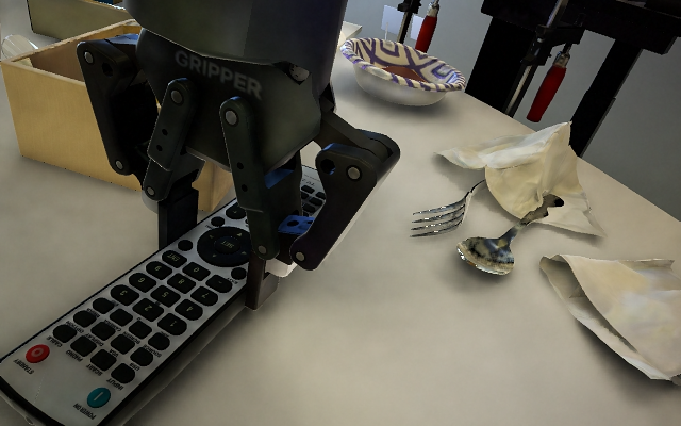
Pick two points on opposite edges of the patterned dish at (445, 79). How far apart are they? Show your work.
Real span ≈ 12.1 cm
Edge pixels: (344, 55), (452, 91)
Apparent span = sqrt((452 - 344)^2 + (91 - 55)^2) = 114 px
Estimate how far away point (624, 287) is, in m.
0.298
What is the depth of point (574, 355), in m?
0.252
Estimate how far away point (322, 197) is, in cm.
28.2
